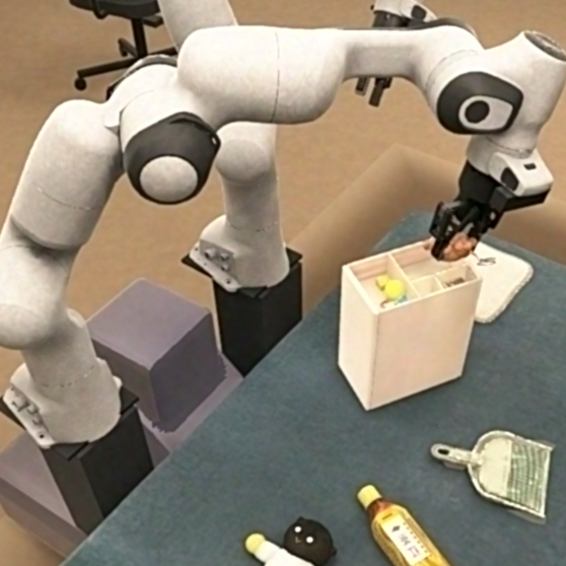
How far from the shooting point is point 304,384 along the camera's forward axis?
139.4 centimetres

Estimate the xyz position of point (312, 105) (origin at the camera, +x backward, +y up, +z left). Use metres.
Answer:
(-0.932, 0.212, -0.037)

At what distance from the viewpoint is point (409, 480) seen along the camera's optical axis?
48.49 inches

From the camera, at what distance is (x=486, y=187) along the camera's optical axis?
1077mm

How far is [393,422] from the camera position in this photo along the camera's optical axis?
52.09 inches

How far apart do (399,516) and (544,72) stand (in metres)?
0.659

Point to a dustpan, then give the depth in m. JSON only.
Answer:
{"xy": [492, 472], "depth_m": 1.217}

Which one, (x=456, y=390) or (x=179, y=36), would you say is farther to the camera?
(x=456, y=390)

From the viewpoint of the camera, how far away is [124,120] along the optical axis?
948 mm

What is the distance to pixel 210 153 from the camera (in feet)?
3.031

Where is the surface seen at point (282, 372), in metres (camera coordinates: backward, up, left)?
(-1.418, -0.171, 0.001)

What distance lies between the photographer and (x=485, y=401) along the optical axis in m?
1.353

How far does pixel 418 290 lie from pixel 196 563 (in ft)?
1.866

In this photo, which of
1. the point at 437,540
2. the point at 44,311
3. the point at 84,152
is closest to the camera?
the point at 84,152

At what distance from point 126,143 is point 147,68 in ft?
0.398

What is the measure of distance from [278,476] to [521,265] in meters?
0.744

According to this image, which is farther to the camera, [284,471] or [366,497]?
[284,471]

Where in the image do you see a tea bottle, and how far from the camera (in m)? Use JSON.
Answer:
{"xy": [411, 551], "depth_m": 1.073}

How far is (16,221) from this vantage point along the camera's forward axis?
1024 millimetres
